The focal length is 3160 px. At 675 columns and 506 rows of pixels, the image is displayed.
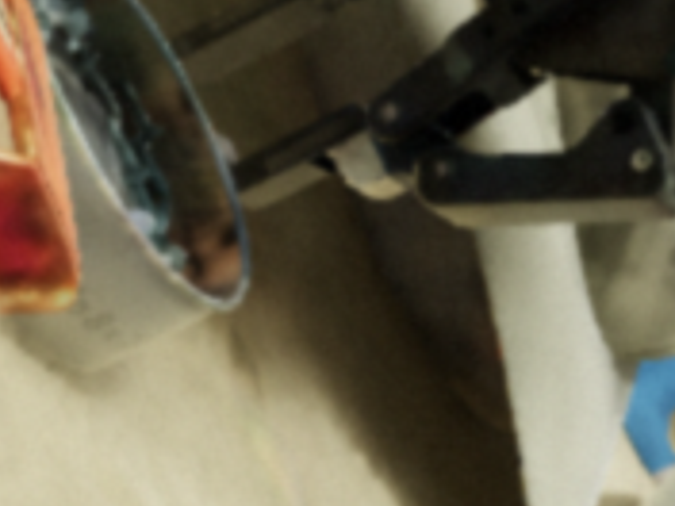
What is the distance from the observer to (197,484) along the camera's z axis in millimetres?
667

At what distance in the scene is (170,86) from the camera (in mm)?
672

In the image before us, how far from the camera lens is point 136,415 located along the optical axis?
2.138 ft

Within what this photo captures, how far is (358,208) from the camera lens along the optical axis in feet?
2.91

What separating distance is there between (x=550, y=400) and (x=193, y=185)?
0.17m

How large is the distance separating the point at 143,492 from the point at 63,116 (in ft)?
0.29

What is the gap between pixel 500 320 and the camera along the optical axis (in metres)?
0.77

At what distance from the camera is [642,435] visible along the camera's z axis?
3.541 feet

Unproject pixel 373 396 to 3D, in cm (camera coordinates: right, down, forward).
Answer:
(0.9, 3.7, 82.1)

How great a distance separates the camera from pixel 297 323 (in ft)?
2.58

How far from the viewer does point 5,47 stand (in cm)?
50.6

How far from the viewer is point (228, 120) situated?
2.672 ft

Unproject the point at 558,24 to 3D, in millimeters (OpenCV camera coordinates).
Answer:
(50, -52, 725)

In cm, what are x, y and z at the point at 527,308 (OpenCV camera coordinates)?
(4.8, 1.4, 79.5)
